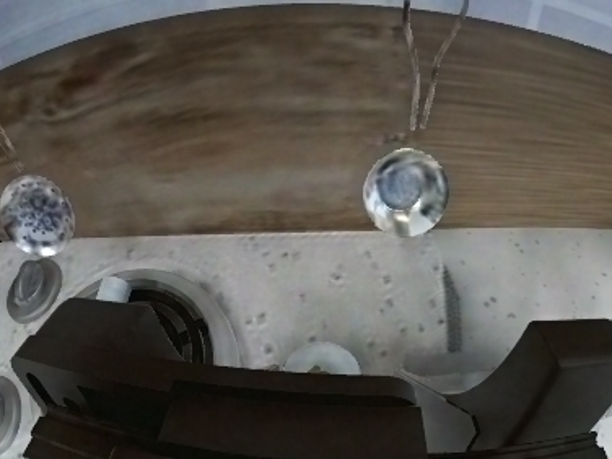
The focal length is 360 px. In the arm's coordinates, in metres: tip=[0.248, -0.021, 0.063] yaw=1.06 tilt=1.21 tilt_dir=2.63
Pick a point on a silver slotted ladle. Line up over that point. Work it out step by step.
Silver slotted ladle: at (26, 243)
Where the gripper would land: (335, 384)
Gap right in the picture ≈ -0.179 m
Gap up in the picture ≈ 0.041 m
Picture right, in the arm's axes = (cos(yaw), sin(yaw)) = (cos(1.06), sin(1.06)) = (0.489, 0.872)
Picture up, in the arm's axes = (-sin(yaw), cos(yaw)) = (-0.872, 0.489)
Move = gap right * picture right + gap up * picture up = -0.179 * (0.489, 0.872) + 0.041 * (-0.872, 0.489) = (-0.123, -0.136) m
Goal = tip + move = (0.248, -0.021) + (-0.123, -0.136) = (0.125, -0.157) m
Distance to move = sqrt((-0.123)^2 + (-0.136)^2) = 0.183 m
Lined up before the move (within 0.02 m)? 0.183 >= 0.02, so no
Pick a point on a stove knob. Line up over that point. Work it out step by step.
Stove knob: at (25, 288)
Where the gripper would land: (335, 384)
Gap right in the picture ≈ -0.211 m
Gap up in the picture ≈ 0.033 m
Picture right, in the arm's axes = (cos(yaw), sin(yaw)) = (cos(1.06), sin(1.06)) = (0.489, 0.872)
Picture up, in the arm's axes = (-sin(yaw), cos(yaw)) = (-0.872, 0.489)
Move = gap right * picture right + gap up * picture up = -0.211 * (0.489, 0.872) + 0.033 * (-0.872, 0.489) = (-0.132, -0.168) m
Goal = tip + move = (0.248, -0.021) + (-0.132, -0.168) = (0.116, -0.189) m
Distance to move = sqrt((-0.132)^2 + (-0.168)^2) = 0.214 m
Lined up before the move (within 0.02 m)? 0.214 >= 0.02, so no
